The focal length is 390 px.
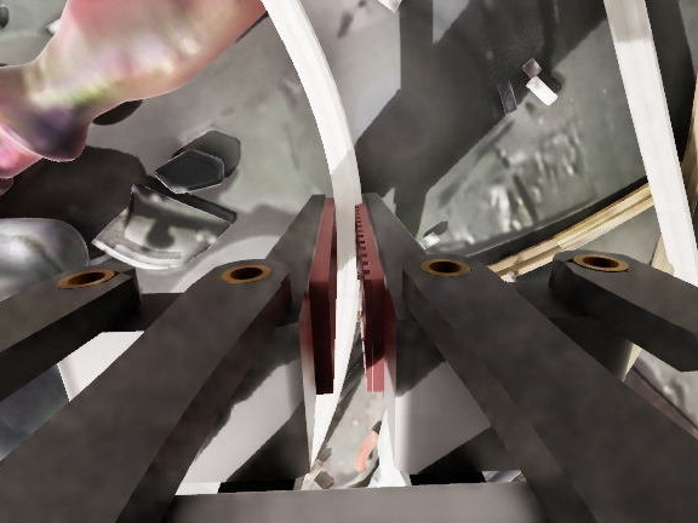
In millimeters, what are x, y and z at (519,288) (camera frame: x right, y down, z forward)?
(23, 4, 53)

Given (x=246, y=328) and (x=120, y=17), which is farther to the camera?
(x=120, y=17)

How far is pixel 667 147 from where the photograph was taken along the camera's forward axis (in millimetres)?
119

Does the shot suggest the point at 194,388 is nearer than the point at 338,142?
Yes

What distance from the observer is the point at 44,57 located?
0.103m

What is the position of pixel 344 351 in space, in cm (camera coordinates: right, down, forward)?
(-0.1, 2.9, 12.6)

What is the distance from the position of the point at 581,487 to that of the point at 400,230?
0.065m

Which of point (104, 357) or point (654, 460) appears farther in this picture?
point (104, 357)

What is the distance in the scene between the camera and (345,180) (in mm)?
112

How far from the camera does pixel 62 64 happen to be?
0.101 metres

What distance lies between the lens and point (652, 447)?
2.2 centimetres

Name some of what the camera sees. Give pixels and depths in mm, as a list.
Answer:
- long white strip (640, 78): 118 mm
- shiny curved wedge (183, 233): 139 mm
- small black slab (181, 171): 130 mm

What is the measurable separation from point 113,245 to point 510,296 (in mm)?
141

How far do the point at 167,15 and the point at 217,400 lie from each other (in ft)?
0.337

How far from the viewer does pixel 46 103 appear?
0.105 m

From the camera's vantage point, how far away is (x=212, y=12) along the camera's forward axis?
0.327 ft

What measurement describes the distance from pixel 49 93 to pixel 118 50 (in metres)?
0.025

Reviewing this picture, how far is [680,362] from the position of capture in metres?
0.034
